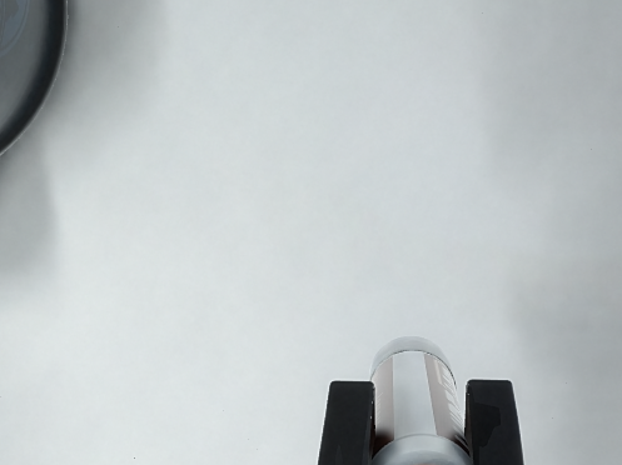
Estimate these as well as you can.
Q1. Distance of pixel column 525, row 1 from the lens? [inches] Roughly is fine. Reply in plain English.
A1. Pixel column 525, row 1 lies at roughly 13 in from the camera.

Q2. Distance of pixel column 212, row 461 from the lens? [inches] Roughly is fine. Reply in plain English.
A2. Pixel column 212, row 461 lies at roughly 14 in from the camera.

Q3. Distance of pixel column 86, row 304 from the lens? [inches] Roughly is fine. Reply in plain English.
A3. Pixel column 86, row 304 lies at roughly 14 in from the camera.

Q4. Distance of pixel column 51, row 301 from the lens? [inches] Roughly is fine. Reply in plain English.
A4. Pixel column 51, row 301 lies at roughly 14 in from the camera.

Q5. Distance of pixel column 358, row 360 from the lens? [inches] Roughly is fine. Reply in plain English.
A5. Pixel column 358, row 360 lies at roughly 14 in from the camera.

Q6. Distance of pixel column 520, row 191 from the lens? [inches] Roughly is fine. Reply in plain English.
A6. Pixel column 520, row 191 lies at roughly 13 in from the camera.

